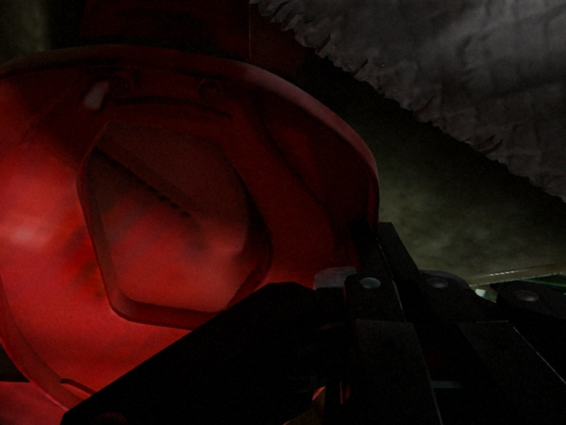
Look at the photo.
Operator: The spot at pixel x=254, y=342 — depth in millimetres? Answer in JSON.
Robot: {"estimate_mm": 104}
Operator: The spot at pixel x=432, y=222 — depth in millimetres? Answer in JSON.
Robot: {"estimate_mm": 305}
Operator: The spot at pixel x=191, y=220 — depth in millimetres? Answer in JSON.
Robot: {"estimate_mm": 183}
Operator: The spot at pixel x=535, y=237 — depth in millimetres? Answer in JSON.
Robot: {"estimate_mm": 301}
Operator: The spot at pixel x=564, y=73 — depth in millimetres? Answer in JSON.
Robot: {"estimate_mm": 222}
Operator: The spot at pixel x=389, y=119 — depth in millimetres? Answer in JSON.
Robot: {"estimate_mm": 270}
